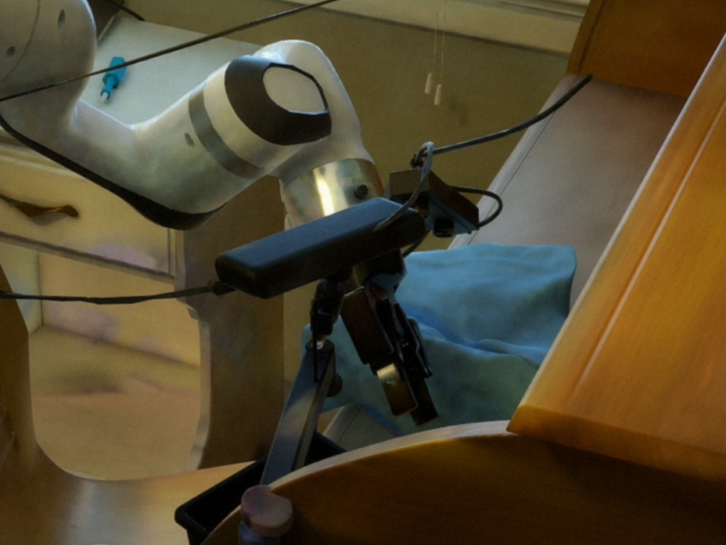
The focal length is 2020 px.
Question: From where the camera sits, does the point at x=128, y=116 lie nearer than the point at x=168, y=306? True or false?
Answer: true

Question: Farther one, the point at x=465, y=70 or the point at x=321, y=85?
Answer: the point at x=465, y=70

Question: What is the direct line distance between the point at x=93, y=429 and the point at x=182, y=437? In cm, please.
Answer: 13 cm

